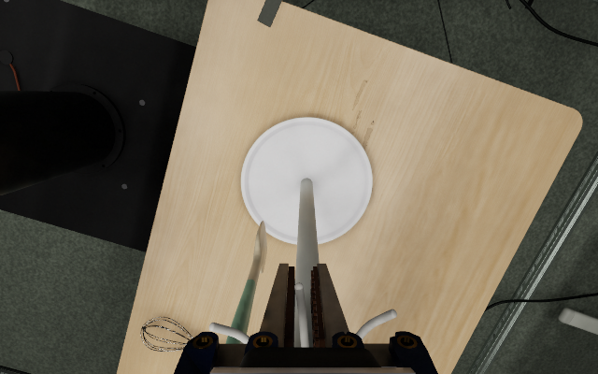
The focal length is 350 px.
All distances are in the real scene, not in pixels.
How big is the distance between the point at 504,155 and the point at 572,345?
1254 millimetres

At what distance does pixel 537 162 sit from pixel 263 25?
18.80 inches

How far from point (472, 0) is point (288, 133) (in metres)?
0.87

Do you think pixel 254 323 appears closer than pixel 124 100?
Yes

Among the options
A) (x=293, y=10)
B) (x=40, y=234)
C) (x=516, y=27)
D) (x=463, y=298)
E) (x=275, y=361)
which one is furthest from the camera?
(x=40, y=234)

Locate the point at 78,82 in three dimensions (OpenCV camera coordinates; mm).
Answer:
(-465, -220, 737)

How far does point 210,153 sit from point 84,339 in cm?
121.1

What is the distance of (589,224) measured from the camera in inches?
47.89

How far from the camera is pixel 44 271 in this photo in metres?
1.26

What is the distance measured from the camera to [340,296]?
0.62 metres

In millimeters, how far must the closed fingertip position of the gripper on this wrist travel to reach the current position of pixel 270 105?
409

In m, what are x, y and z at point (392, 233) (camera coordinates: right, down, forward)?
(0.158, 0.078, 0.588)

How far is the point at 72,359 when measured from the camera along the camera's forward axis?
1.35 m

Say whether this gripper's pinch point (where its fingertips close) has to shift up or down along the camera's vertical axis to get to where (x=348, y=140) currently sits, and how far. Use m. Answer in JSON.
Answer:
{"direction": "up", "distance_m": 0.119}

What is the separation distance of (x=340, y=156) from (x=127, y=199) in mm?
532

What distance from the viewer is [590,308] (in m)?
1.30

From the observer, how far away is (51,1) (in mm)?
698

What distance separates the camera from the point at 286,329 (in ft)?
0.40

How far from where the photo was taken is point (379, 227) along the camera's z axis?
58.5 cm

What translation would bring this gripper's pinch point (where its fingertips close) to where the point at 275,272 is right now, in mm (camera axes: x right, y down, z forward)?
(-43, 101, 438)

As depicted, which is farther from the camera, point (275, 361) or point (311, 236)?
point (311, 236)

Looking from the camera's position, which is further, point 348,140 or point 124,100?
point 124,100

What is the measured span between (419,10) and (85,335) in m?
1.62

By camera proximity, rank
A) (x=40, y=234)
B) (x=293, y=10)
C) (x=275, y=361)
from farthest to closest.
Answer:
1. (x=40, y=234)
2. (x=293, y=10)
3. (x=275, y=361)

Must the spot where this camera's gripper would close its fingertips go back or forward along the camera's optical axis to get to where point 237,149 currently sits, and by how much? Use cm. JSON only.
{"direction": "forward", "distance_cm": 38.5}

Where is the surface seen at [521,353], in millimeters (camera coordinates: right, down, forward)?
(862, 645, 1349)

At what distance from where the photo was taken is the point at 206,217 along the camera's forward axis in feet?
1.90
